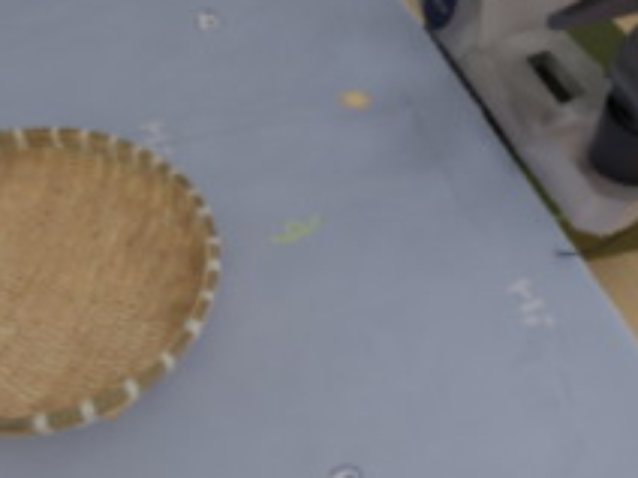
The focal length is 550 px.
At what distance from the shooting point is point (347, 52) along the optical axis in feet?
2.412

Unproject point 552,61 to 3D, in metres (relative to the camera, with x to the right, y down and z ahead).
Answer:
(0.289, -0.219, 0.706)

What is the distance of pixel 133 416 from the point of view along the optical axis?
0.412 metres

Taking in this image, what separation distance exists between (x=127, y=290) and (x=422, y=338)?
264 mm

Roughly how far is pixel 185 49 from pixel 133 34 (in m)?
0.069

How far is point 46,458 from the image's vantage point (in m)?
0.386

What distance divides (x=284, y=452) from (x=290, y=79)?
0.452m

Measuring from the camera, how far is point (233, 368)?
17.59 inches

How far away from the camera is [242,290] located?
19.44 inches

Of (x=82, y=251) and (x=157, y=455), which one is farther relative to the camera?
(x=82, y=251)

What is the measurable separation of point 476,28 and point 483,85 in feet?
0.249

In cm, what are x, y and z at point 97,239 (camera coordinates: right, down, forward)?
(-20.6, 0.2, 50.3)

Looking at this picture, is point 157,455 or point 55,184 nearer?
point 157,455

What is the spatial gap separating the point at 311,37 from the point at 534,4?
28.4cm

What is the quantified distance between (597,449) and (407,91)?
45.4cm

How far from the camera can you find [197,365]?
444 mm

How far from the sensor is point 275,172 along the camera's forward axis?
1.928 ft

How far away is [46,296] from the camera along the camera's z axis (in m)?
0.460

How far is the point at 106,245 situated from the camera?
50.1 centimetres

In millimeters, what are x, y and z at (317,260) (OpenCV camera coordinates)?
(-3, 22, 525)
